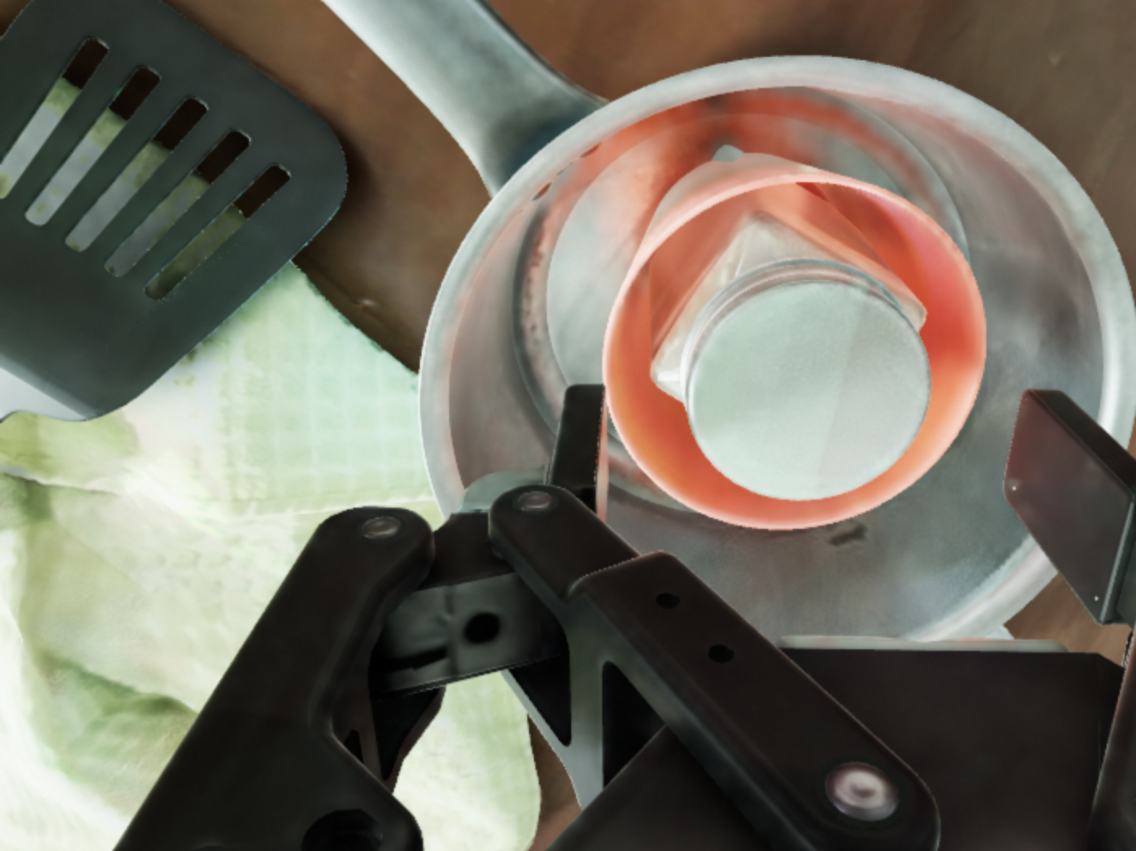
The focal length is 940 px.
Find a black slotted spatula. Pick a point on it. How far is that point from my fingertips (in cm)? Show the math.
Where the fingertips would meet: at (801, 413), depth ~ 17.1 cm
Black slotted spatula: at (51, 296), depth ~ 22.7 cm
Forward = object depth - fingertip depth = 22.7 - 17.1 = 5.6 cm
Right of the fingertips ~ -17.1 cm
Down from the fingertips ~ -2.5 cm
Distance = sqrt(forward**2 + right**2 + down**2) = sqrt(5.6**2 + (-17.1)**2 + (-2.5)**2) = 18.2 cm
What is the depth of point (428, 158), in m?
0.262
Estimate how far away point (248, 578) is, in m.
0.292
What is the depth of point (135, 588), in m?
0.288
